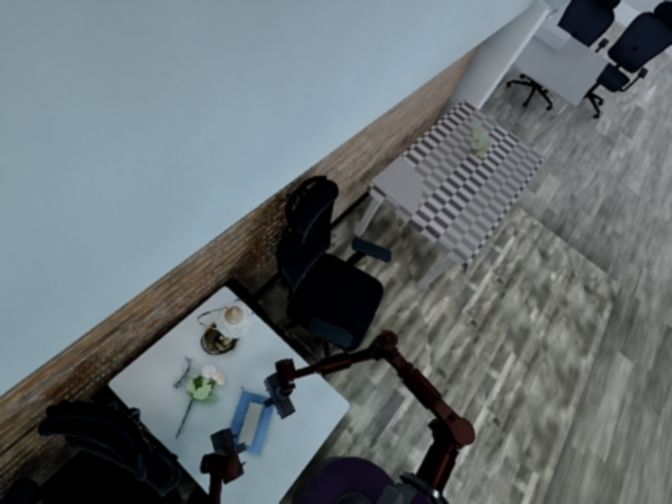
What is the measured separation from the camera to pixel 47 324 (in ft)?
2.459

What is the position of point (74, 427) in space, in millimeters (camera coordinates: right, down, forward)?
(-761, 509, 1046)

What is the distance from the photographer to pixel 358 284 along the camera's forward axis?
2.238 meters

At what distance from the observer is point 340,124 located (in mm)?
1247

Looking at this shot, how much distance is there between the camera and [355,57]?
1.002 metres

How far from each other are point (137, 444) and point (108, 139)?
2.932 ft

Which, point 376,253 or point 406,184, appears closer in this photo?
point 376,253

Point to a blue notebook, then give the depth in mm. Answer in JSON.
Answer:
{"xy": [238, 421], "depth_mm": 1459}

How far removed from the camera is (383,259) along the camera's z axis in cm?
212.0

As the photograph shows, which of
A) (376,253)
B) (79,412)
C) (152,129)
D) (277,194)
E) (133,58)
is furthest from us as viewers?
(376,253)

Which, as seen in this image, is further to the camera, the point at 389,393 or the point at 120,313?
the point at 389,393

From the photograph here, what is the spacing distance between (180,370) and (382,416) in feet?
4.513

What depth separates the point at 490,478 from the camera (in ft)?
7.548

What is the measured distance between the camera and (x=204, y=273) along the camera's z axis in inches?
60.79

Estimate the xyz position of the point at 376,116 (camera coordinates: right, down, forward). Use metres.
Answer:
(0.165, -0.561, 1.486)

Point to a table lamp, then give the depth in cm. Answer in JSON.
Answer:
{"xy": [218, 336], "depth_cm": 158.3}

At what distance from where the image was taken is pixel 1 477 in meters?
1.339

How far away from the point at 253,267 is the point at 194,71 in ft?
4.845

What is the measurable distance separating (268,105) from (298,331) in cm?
184.7
